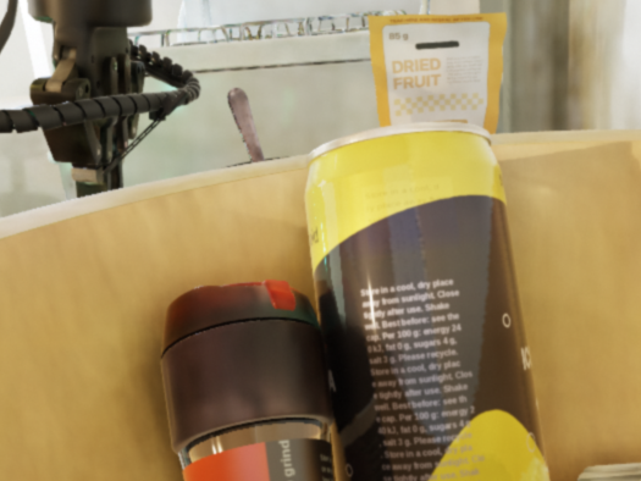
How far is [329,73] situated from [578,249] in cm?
77.3

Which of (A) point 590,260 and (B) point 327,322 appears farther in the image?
(A) point 590,260

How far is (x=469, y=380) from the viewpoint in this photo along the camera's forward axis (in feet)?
0.535

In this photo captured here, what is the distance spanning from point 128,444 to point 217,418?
1.49 inches

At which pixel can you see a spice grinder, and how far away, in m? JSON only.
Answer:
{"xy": [242, 370], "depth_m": 0.159}

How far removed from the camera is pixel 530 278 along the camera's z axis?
0.223m

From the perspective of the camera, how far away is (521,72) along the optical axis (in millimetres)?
1873

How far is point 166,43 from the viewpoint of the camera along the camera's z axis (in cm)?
106.0

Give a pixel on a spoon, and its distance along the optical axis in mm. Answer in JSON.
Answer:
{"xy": [246, 115], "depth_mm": 455}

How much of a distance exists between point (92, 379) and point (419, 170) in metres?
0.098

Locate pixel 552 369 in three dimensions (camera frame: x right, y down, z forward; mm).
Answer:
(75, 42, 219)

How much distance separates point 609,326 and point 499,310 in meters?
0.066

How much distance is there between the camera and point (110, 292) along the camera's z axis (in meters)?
0.186

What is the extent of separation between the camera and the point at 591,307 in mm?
217

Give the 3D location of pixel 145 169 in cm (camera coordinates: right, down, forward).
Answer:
(-26.6, -10.9, 105.3)

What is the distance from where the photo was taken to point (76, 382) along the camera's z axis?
17.4 cm

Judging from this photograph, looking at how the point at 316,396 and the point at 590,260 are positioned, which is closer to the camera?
the point at 316,396

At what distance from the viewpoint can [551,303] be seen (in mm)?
221

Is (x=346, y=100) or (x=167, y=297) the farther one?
(x=346, y=100)
